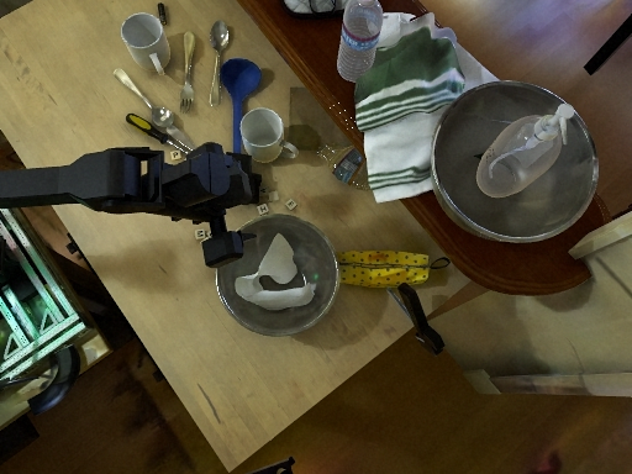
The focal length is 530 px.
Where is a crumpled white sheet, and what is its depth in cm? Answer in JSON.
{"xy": [285, 266], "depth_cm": 99.8}
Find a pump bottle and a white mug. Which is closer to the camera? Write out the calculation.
Pump bottle: at (532, 149), depth: about 74.1 cm
White mug: at (264, 149), depth: about 101.9 cm
Comparison: 74.1 < 101.9
Answer: pump bottle
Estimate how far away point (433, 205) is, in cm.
92.7
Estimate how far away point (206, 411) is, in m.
0.971
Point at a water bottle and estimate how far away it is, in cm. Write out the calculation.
Location: (365, 42)
Opposite edges: (340, 37), (377, 43)
Size in the image = sqrt((377 - 340)^2 + (43 - 37)^2) = 37 px
True size: about 6.1 cm
Depth = focal length * true size / size in the image = 530 * 6.1 / 37 = 87.4 cm
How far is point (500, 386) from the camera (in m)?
1.673
